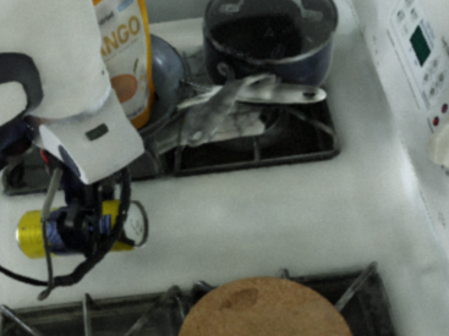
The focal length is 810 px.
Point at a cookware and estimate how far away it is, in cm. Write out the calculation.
Location: (269, 33)
Opposite edges: (203, 25), (338, 14)
Size in pixels = √((338 − 203)² + (25 − 14)²) = 135 px
True size ≈ 16.7 cm
Depth = focal length × true size ÷ size in pixels = 810 × 16.7 ÷ 135 = 100.2 cm
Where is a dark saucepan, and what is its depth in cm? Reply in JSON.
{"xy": [239, 75], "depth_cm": 99.9}
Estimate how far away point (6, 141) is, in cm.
77.0
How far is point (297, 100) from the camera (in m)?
0.95
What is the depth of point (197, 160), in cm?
108.4
